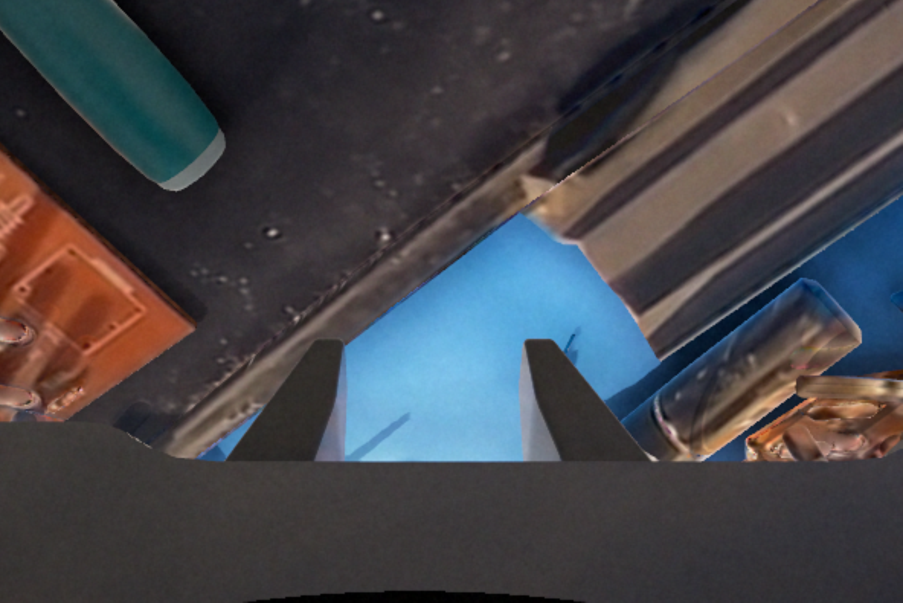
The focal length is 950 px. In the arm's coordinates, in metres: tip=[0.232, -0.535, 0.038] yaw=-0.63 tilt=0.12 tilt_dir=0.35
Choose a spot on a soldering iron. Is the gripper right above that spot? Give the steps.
Soldering iron: pixel (777, 361)
Spot straight below the gripper: (410, 208)
Error right in the picture: about 0.072 m
Error up in the picture: about -0.031 m
Picture right, in the arm's axes = (cos(yaw), sin(yaw)) = (cos(-0.63), sin(-0.63)) = (0.808, -0.589)
Picture up, in the arm's axes = (-sin(yaw), cos(yaw)) = (0.589, 0.808)
Move = error right * picture right + error up * picture up = 0.072 * (0.808, -0.589) + (-0.031) * (0.589, 0.808) = (0.040, -0.067) m
New position = tip + move = (0.232, -0.535) + (0.040, -0.067) = (0.272, -0.602) m
Length of the move = sqrt(0.040^2 + (-0.067)^2) = 0.078 m
Lined up (within 0.02 m)? 0.078 >= 0.02, so no
